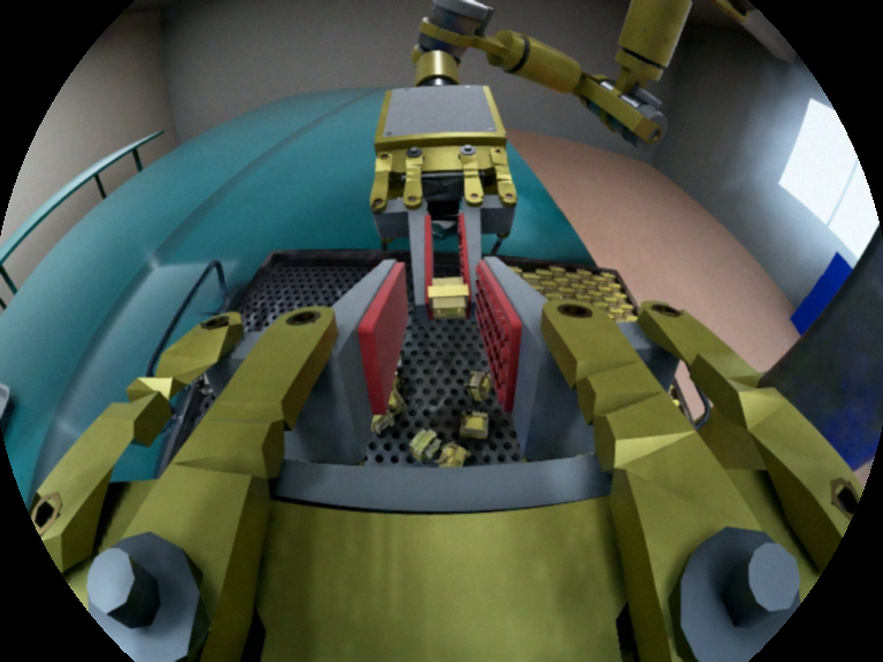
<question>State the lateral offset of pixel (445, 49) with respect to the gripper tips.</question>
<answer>right by 6mm</answer>
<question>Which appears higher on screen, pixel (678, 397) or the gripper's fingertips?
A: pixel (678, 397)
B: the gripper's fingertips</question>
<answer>B: the gripper's fingertips</answer>
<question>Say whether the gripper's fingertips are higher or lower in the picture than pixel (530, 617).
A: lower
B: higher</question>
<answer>B: higher</answer>
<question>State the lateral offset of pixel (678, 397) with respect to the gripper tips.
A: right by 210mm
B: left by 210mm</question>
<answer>A: right by 210mm</answer>
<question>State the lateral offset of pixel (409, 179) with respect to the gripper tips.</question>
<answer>left by 18mm</answer>
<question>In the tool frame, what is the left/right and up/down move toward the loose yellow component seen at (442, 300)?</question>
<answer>right by 1mm, then down by 12mm</answer>
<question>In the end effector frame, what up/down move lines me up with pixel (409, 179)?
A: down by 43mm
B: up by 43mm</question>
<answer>B: up by 43mm</answer>
